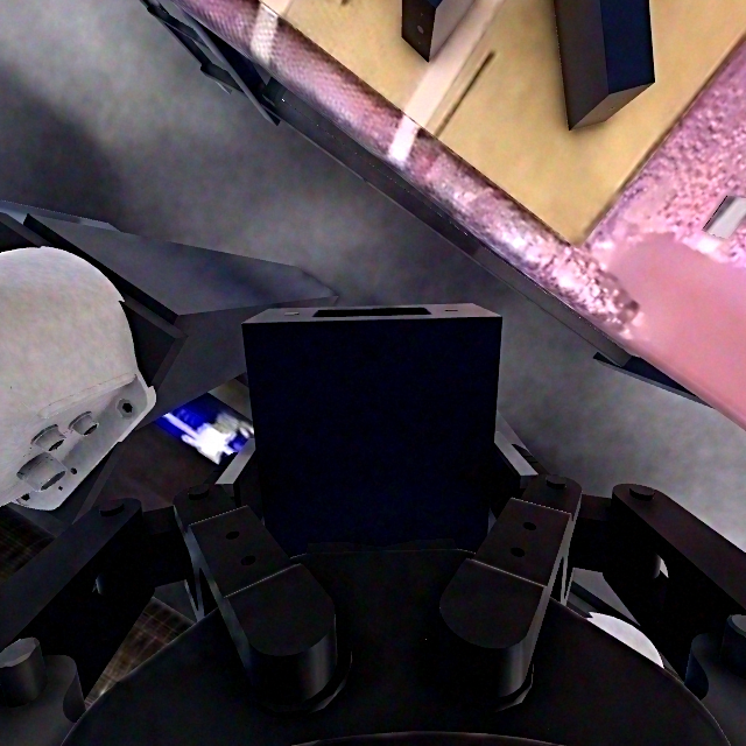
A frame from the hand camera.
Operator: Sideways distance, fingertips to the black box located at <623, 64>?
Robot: I need to move sideways to line up with the black box located at <623, 64>, and the move is 19.4cm to the right.
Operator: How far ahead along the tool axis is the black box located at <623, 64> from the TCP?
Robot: Looking down the gripper's axis, the fingertips are behind the black box located at <623, 64> by 20.5cm.
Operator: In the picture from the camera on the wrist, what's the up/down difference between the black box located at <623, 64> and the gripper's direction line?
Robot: From the hand camera's perspective, the black box located at <623, 64> is offset from the gripper centerline by 22.8cm up.
